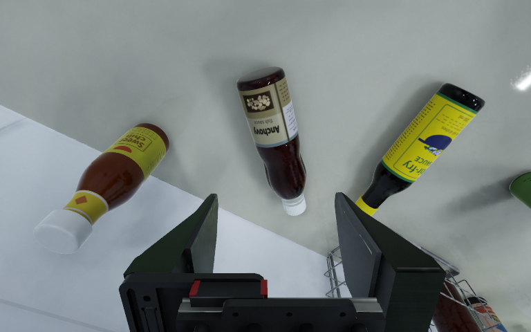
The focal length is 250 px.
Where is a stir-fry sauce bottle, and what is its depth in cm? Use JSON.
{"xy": [422, 130], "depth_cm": 26.8}
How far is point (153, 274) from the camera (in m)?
0.105
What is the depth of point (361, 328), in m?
0.092
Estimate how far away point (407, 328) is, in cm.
11.9
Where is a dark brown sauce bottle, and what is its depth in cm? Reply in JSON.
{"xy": [276, 138], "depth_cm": 26.2}
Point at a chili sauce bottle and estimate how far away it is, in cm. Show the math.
Location: (122, 168)
Opposite edges: (98, 155), (136, 192)
Span in the image = √((136 − 98)² + (192 − 155)²) = 53 px
True span ≈ 5.0 cm
Depth = focal length × true span / span in the image = 250 × 5.0 / 53 = 23.6 cm
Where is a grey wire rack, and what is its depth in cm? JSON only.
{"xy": [458, 272], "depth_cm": 43.4}
